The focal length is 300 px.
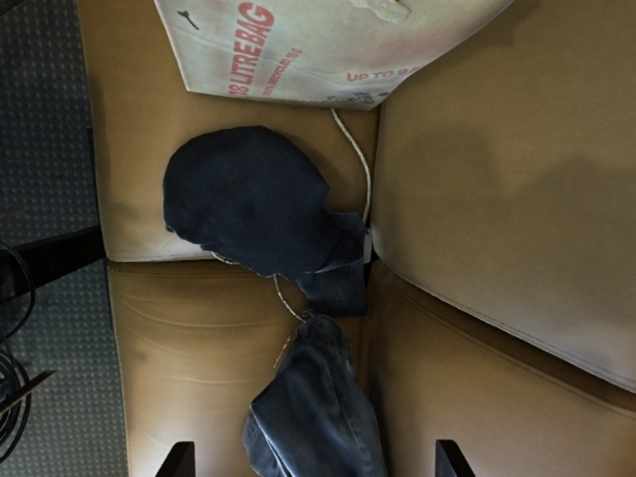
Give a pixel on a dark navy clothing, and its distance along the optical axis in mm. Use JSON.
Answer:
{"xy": [260, 179], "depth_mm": 462}

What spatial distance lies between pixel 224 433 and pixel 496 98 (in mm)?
709

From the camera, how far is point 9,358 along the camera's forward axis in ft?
1.494

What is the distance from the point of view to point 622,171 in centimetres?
22.9

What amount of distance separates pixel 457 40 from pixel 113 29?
0.511 metres

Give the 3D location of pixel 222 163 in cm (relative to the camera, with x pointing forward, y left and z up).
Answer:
(45.8, 14.4, 11.3)

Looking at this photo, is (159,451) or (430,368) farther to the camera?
(159,451)

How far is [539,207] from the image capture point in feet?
0.910

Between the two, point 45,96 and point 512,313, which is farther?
point 45,96

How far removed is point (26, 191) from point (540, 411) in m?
1.299

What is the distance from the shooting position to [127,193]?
0.522 metres

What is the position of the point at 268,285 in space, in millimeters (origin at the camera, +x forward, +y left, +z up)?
(597, 97, -92)

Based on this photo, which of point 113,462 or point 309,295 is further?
point 113,462

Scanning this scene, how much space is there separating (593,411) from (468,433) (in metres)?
0.135

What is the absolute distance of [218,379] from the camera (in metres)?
0.581

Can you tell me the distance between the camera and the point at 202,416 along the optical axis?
23.28 inches

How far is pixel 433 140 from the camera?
0.375 meters

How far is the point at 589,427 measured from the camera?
0.267 meters
